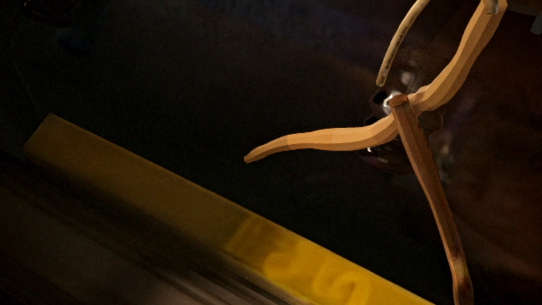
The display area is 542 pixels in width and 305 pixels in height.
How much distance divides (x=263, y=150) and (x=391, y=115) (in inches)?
4.67

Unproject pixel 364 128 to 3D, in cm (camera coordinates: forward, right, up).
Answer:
(38.0, 5.9, 1.5)

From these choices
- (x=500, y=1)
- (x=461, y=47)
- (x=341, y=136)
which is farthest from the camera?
(x=341, y=136)

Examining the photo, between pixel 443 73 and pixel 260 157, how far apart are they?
0.190 meters

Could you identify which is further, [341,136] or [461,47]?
[341,136]

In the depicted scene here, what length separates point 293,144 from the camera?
41.9 centimetres

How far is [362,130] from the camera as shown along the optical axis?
0.379 meters

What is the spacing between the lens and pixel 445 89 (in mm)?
273

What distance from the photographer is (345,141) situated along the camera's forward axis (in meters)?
0.389

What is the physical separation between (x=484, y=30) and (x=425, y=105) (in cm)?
7.0

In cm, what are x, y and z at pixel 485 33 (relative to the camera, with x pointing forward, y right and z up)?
(23.4, 8.4, 4.6)

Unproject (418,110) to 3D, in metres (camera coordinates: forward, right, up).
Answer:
(0.313, 0.077, 0.022)

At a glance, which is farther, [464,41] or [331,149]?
[331,149]

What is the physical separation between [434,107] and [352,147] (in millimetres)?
99

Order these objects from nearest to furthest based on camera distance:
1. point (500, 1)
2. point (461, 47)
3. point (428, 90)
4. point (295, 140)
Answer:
point (500, 1)
point (461, 47)
point (428, 90)
point (295, 140)

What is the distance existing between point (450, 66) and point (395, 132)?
0.095m

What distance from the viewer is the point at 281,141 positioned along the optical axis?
0.424 metres

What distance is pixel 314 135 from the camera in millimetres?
408

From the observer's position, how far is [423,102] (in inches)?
11.67

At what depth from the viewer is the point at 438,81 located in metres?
0.275

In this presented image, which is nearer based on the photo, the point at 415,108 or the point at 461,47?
the point at 461,47

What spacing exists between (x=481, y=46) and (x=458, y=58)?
1.4cm

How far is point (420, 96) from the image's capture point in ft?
0.978
